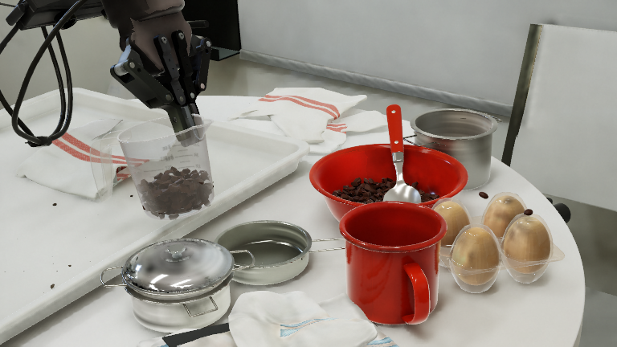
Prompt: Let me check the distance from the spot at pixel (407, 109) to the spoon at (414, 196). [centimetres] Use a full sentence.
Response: The direct distance between the spot at pixel (407, 109) and the spoon at (414, 196) works out to 97.3cm.

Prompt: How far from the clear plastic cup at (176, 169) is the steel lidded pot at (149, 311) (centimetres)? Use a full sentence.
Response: The 3D distance between the steel lidded pot at (149, 311) and the clear plastic cup at (176, 169) comes to 13.5cm.

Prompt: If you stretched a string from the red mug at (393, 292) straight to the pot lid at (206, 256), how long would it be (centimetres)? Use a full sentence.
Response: The red mug at (393, 292) and the pot lid at (206, 256) are 16.5cm apart.

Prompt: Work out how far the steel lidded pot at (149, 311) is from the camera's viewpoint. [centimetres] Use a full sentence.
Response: The scene depth at the steel lidded pot at (149, 311) is 73.5cm.

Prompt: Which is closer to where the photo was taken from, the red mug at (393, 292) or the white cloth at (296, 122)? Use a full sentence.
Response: Of the red mug at (393, 292) and the white cloth at (296, 122), the shallower in depth is the red mug.

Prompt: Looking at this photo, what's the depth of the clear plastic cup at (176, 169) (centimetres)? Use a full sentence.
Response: The z-distance from the camera to the clear plastic cup at (176, 169) is 79.3cm.

